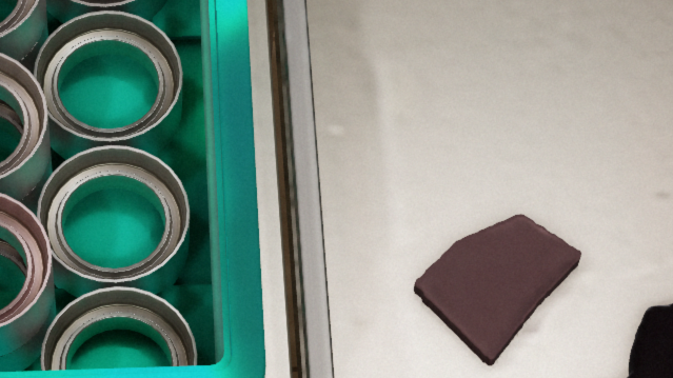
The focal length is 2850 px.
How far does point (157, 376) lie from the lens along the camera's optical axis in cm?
118.1

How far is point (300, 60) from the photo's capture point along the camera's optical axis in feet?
4.513

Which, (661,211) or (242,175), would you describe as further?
(661,211)

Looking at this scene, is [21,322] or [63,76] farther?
[63,76]

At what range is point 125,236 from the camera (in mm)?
1336

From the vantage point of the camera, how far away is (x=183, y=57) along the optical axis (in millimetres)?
1380

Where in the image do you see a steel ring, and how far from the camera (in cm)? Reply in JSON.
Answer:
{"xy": [26, 166], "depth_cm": 128.3}

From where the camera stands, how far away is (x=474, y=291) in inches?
52.38

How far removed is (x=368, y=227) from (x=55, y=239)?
0.150m

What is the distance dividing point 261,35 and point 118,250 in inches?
5.39

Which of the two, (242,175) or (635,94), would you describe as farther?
(635,94)

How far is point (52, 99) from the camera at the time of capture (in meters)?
1.343

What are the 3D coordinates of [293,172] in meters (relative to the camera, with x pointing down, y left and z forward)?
(-0.008, 0.020, 1.354)

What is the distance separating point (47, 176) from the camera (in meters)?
1.324

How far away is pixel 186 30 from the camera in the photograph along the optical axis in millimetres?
1381

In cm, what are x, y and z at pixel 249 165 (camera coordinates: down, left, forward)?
(-1.0, 3.8, 122.7)

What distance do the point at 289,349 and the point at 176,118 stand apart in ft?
0.404
